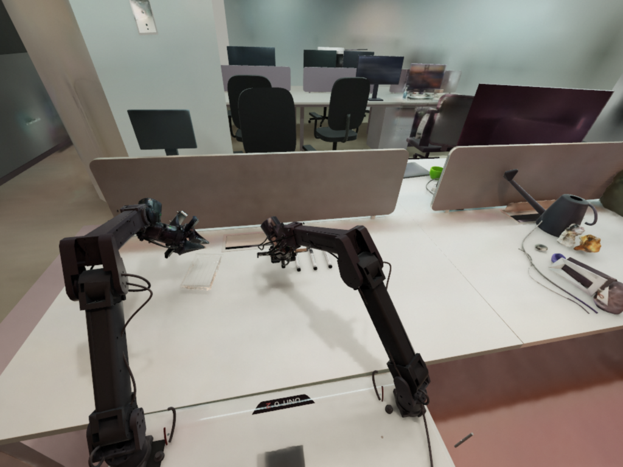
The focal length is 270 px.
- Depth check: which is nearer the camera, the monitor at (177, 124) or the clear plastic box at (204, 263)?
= clear plastic box
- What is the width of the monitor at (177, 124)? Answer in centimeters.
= 20.5
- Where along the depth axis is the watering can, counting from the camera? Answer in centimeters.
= 116.5
